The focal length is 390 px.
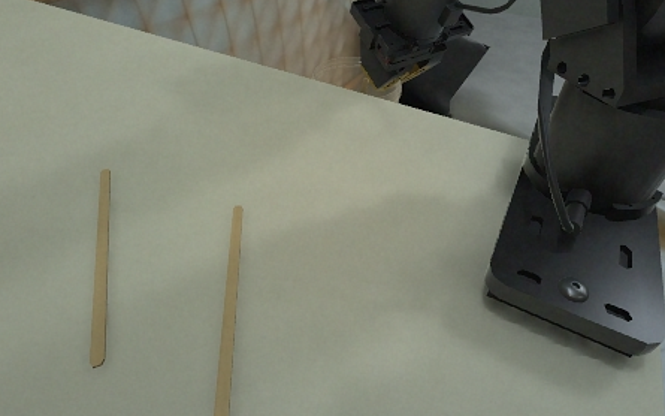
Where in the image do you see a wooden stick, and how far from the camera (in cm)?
(223, 388), 16.3 cm

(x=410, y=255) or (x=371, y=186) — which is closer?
(x=410, y=255)

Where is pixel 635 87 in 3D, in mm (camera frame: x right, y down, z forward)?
(123, -49, 153)

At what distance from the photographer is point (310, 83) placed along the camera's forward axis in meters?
0.356

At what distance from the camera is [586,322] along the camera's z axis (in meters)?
0.161

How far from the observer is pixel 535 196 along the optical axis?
0.213 metres

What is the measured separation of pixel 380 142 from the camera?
0.289 meters

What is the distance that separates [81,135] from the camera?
0.292 m

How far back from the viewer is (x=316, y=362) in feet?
0.563

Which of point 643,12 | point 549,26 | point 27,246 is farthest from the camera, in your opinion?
point 27,246

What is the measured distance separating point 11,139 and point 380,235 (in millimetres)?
274

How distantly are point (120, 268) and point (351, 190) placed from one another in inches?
5.34

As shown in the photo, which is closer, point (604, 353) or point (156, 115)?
point (604, 353)

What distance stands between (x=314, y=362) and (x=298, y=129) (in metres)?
0.182

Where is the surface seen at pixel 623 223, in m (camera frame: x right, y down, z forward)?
(0.150, 0.008, 0.198)

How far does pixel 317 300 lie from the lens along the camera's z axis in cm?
19.3

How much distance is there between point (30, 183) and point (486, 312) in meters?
0.280

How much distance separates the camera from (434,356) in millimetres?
174
